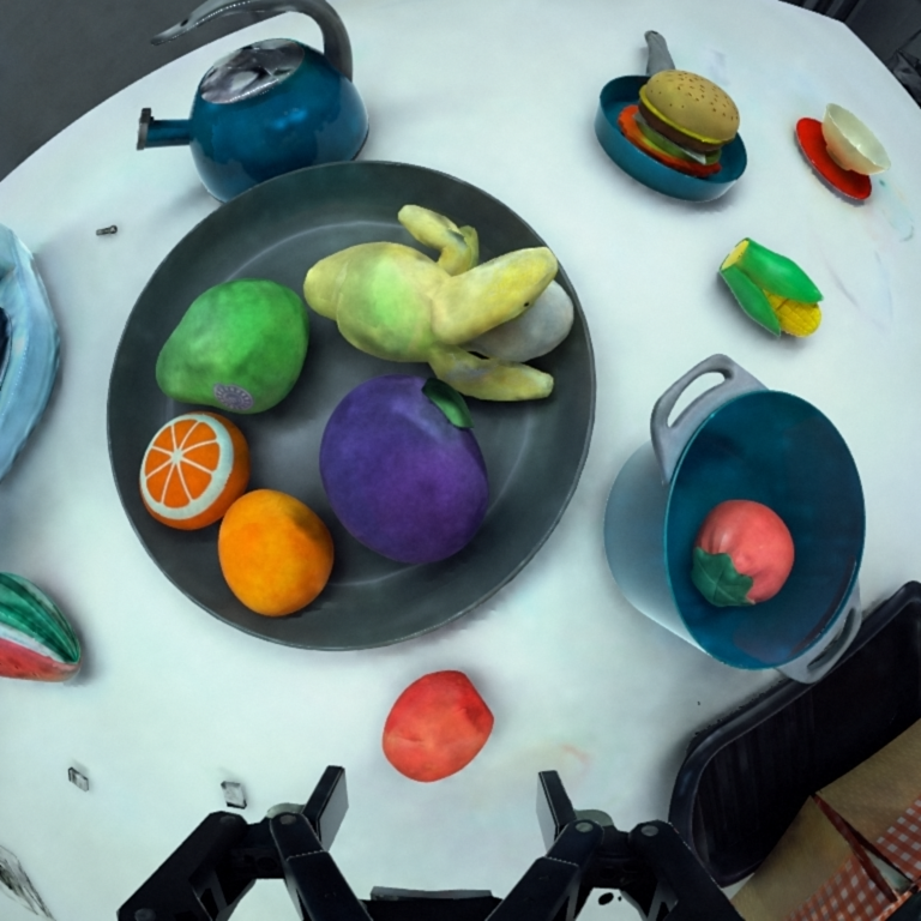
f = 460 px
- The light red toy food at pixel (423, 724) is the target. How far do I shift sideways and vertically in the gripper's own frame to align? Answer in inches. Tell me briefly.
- Move the gripper 0.3in left and 0.7in up.
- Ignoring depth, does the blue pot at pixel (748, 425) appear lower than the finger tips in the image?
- No.
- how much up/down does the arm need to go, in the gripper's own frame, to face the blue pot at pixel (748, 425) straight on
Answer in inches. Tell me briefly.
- 5.9in up in the tool frame.
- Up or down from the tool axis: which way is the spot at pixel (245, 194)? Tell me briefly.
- You'd move up.
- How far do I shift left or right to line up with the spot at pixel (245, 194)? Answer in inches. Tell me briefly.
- Probably 4.4in left.
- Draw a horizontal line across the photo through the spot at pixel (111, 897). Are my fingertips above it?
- Yes.
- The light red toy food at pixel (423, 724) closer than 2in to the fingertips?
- yes
